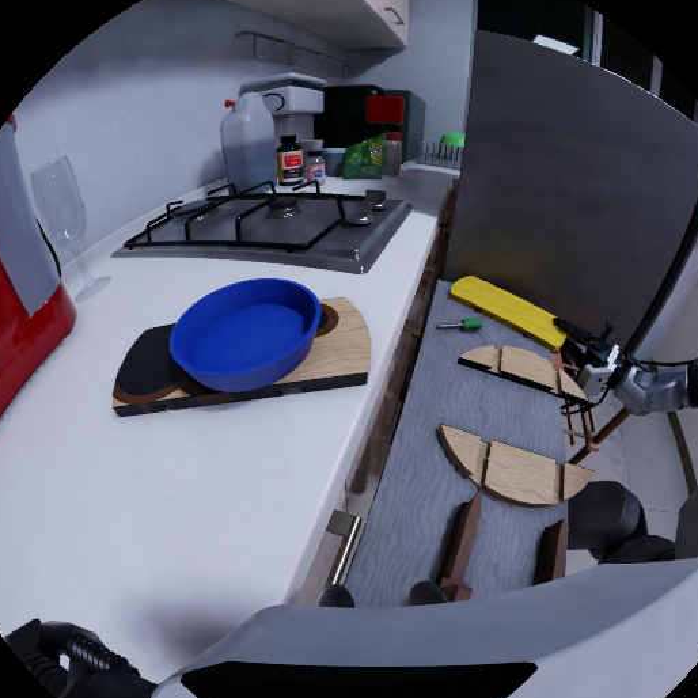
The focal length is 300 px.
- deeper object, the spot at (x=518, y=177) vs the dish at pixel (x=281, y=329): the spot at (x=518, y=177)
- depth order the batten at pixel (x=452, y=577) vs the large translucent container at pixel (x=245, y=159) - farther: the large translucent container
- farther from camera (the spot at (x=327, y=213) vs the scorched plank at pixel (x=148, y=357)): the spot at (x=327, y=213)
- the large translucent container at pixel (x=245, y=159)–the dish at pixel (x=281, y=329) distance: 53 centimetres
